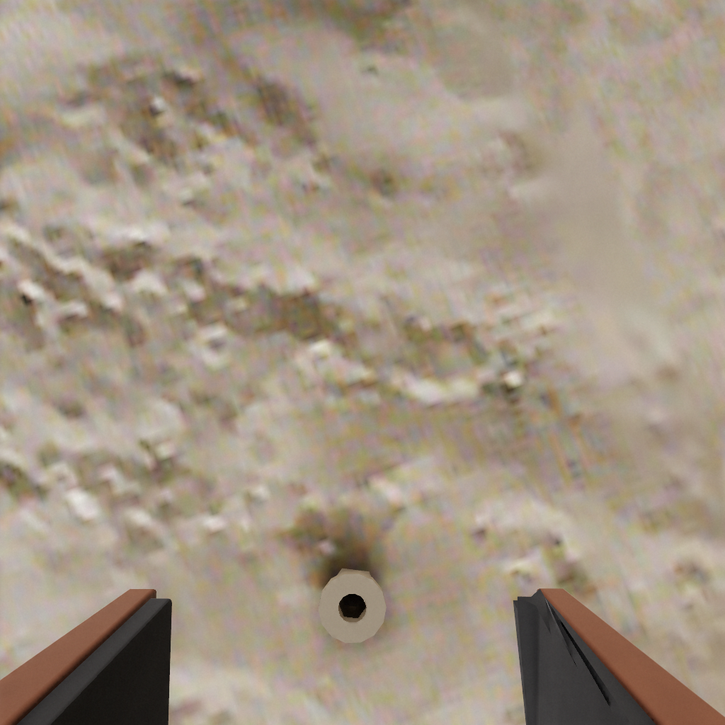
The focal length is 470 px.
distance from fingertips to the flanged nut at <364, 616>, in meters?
0.029 m
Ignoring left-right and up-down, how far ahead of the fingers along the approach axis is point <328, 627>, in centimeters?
2.9 cm
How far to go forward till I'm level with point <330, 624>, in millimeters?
29 mm
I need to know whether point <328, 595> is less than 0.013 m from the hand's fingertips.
no
